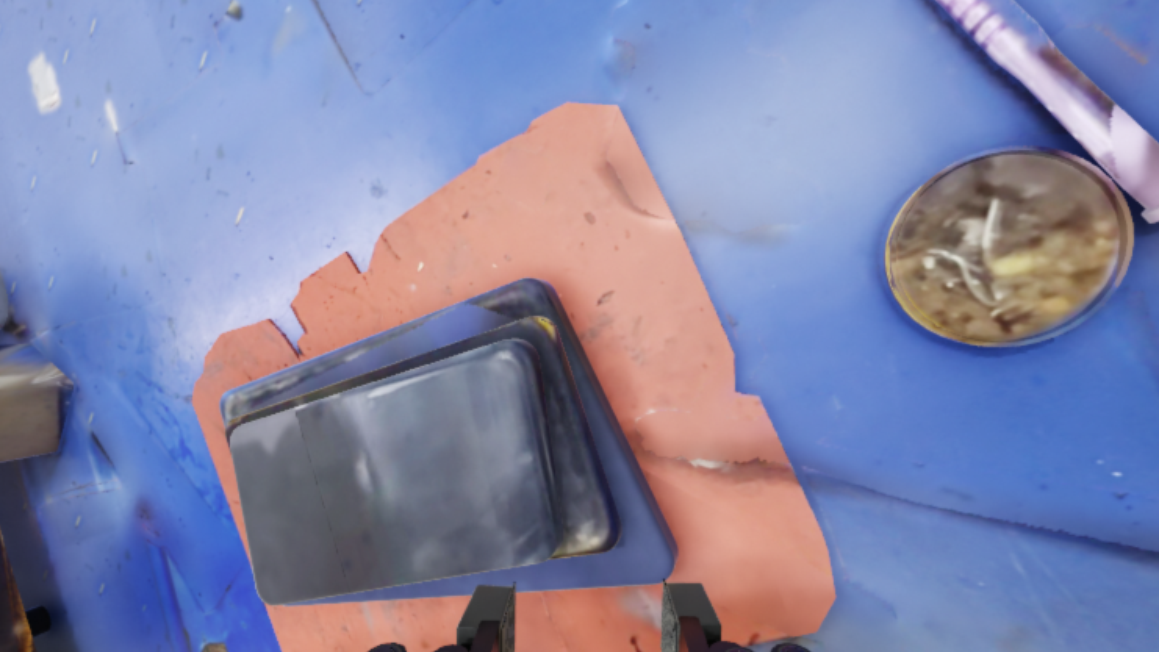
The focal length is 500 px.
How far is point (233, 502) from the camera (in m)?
0.251
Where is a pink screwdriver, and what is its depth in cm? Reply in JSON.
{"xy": [1025, 57], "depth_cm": 12.8}
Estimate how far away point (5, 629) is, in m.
0.285
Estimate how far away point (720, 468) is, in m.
0.169
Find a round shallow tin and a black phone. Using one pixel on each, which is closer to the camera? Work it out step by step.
Round shallow tin: at (983, 280), depth ≈ 13.6 cm
Black phone: at (385, 493), depth ≈ 17.6 cm
Compare the depths: 13.6 < 17.6
Closer: round shallow tin
